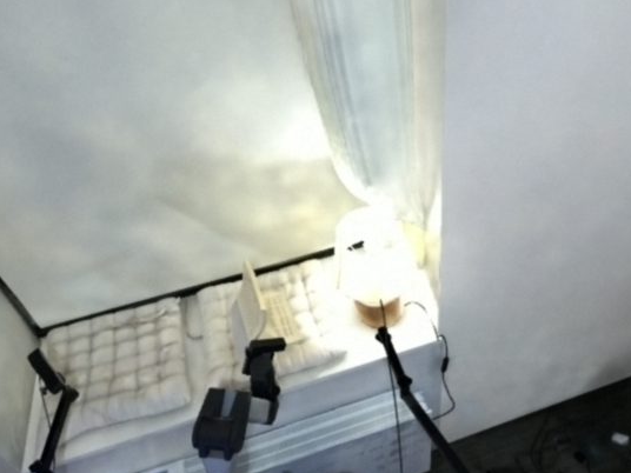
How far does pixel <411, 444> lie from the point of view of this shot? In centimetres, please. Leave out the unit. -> 181
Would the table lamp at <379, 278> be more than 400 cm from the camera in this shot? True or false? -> False.
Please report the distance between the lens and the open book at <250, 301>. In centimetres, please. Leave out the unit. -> 159
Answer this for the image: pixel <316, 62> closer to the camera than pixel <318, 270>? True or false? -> True.
